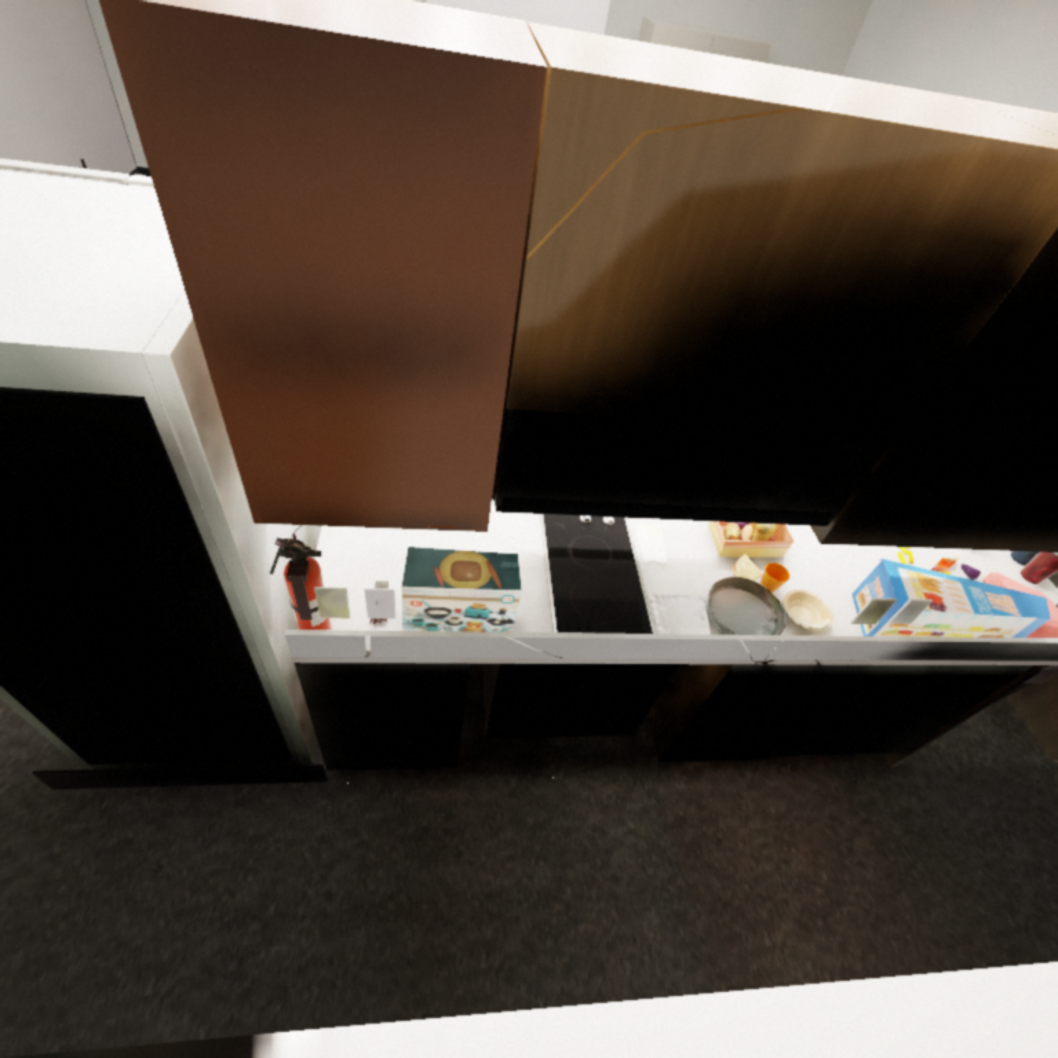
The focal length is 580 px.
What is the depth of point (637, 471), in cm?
111.1
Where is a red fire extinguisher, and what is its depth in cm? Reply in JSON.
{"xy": [306, 571], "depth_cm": 130.3}
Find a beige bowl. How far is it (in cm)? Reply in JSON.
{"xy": [816, 612], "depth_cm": 181.4}
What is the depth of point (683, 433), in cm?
105.0
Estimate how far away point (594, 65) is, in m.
0.69
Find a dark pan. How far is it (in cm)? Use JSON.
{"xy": [733, 602], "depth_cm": 180.2}
